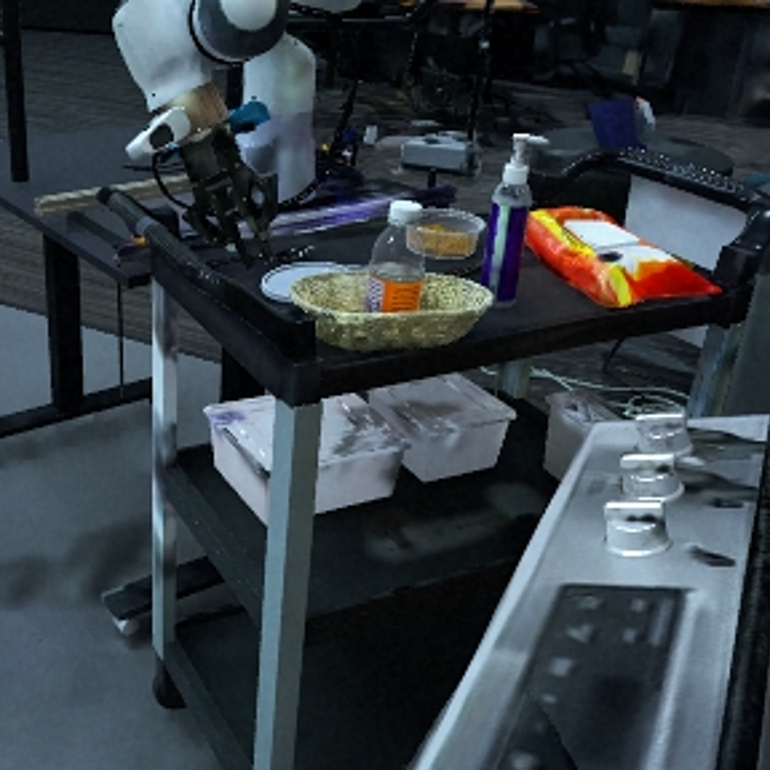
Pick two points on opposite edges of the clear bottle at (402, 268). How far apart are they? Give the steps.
Physical size ≈ 6.2 cm
Edges: (369, 264), (424, 272)
Apparent size = √((424 - 369)² + (272 - 264)²) = 56 px
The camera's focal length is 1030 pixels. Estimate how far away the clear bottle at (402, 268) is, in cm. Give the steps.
Depth = focal length · physical size / apparent size = 1030 · 6.2 / 56 = 114.0 cm
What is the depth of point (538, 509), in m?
1.493
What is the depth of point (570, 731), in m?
0.505
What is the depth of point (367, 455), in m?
1.428
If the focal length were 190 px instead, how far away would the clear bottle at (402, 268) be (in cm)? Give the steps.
Depth = focal length · physical size / apparent size = 190 · 6.2 / 56 = 21.0 cm
